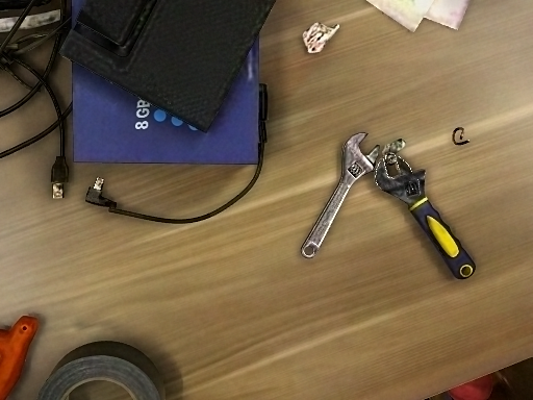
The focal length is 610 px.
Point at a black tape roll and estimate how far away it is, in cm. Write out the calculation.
Pixel: (141, 385)
Opposite edges: (53, 370), (158, 370)
Span in pixels = 158 - 53 = 105 px
Real span ≈ 10.7 cm
Distance = focal length × real span / span in pixels = 610 × 10.7 / 105 = 62.2 cm
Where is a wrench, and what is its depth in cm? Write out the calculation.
Pixel: (447, 250)
Opposite edges: (398, 175), (475, 265)
Span in pixels = √((475 - 398)² + (265 - 175)²) = 118 px
Real span ≈ 13.6 cm
Distance = focal length × real span / span in pixels = 610 × 13.6 / 118 = 70.3 cm
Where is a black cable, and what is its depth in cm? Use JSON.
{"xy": [91, 197], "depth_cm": 63.2}
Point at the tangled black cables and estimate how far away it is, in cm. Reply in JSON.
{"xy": [48, 34], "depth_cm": 60.4}
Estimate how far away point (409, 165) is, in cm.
68.1
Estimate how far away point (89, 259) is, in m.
0.65
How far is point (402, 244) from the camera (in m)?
0.69
